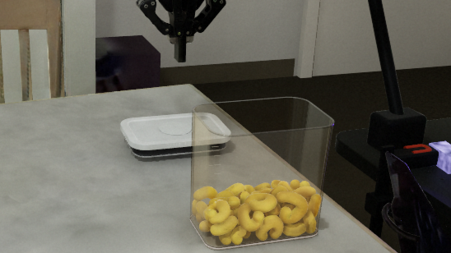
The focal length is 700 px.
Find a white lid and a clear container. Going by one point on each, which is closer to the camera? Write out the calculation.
White lid: pixel (160, 139), depth ≈ 105.3 cm
Clear container: pixel (246, 148), depth ≈ 78.3 cm
Comparison: 78.3 < 105.3
Closer: clear container
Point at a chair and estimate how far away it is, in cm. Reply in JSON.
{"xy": [34, 12], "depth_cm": 157.0}
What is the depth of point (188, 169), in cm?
102.9
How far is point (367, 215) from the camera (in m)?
2.413
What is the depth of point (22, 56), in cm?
158.2
